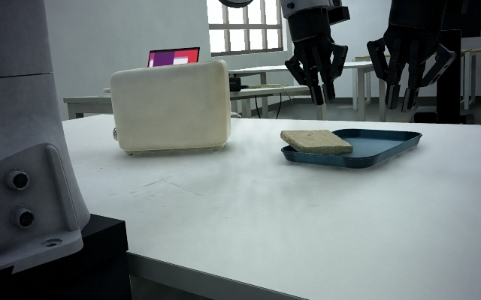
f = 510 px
the cream toaster located at (x=195, y=109) est. width	22.2 centimetres.
estimated depth of the cream toaster located at (x=195, y=109)	93.6 centimetres.
distance the blue tray located at (x=382, y=146) to the cream toaster located at (x=195, y=109)	34.4 centimetres.
